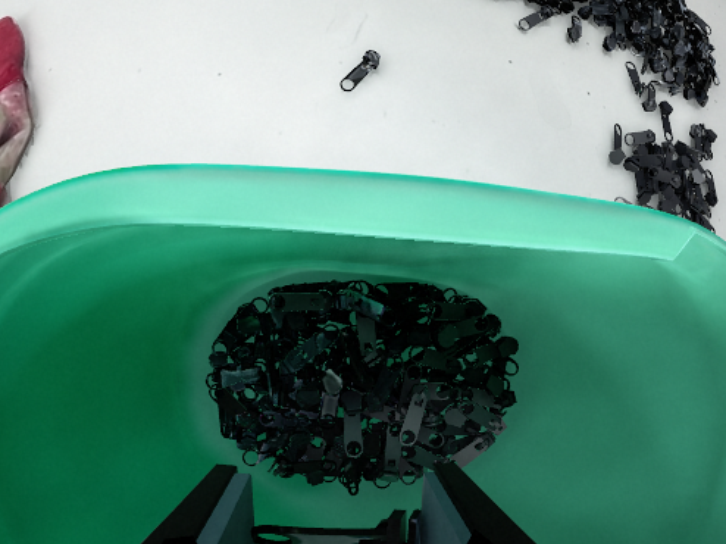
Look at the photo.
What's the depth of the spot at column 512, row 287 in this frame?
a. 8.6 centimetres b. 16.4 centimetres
b. 16.4 centimetres
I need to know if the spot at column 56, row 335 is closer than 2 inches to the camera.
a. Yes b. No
b. No
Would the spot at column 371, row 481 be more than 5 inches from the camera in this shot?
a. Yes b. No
a. Yes
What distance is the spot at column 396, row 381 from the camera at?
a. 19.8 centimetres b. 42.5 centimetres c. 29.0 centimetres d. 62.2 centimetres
a. 19.8 centimetres
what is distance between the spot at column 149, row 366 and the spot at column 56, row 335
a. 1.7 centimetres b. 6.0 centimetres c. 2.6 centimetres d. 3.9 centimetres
b. 6.0 centimetres
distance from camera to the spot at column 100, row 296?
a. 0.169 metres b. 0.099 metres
b. 0.099 metres
